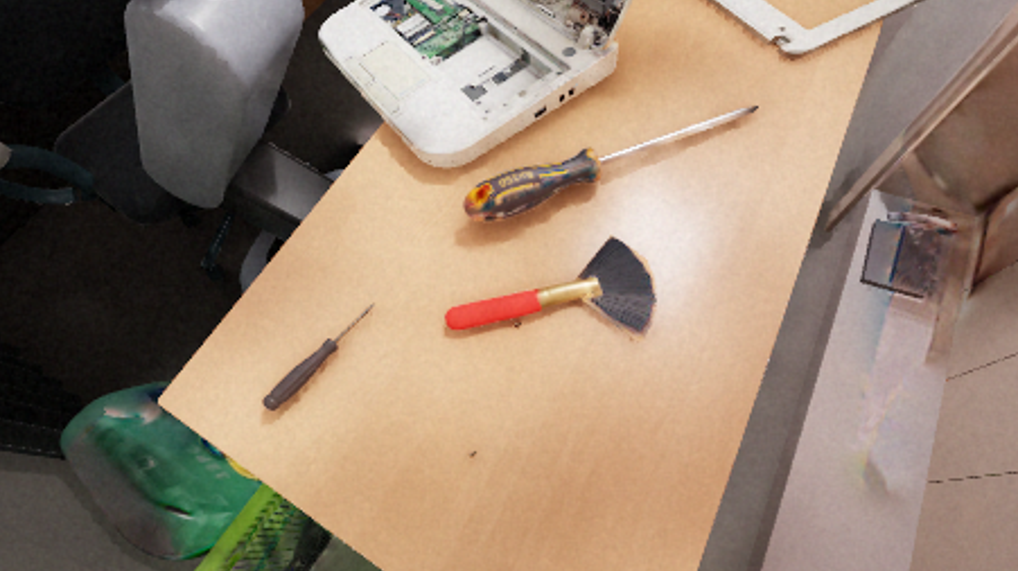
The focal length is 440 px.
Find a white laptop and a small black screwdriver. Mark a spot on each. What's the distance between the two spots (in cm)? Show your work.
White laptop: pixel (457, 48), depth ≈ 45.5 cm
Small black screwdriver: pixel (283, 389), depth ≈ 31.0 cm
Difference across the image ≈ 34.6 cm
Depth difference = 45.5 - 31.0 = 14.5 cm
Distance = sqrt(difference across the image^2 + depth difference^2) = sqrt(34.6^2 + 14.5^2) = 37.5 cm
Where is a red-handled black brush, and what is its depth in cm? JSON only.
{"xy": [615, 278], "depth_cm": 31.9}
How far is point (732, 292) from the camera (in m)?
0.309
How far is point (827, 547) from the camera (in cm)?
33.0
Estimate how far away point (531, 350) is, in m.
0.312
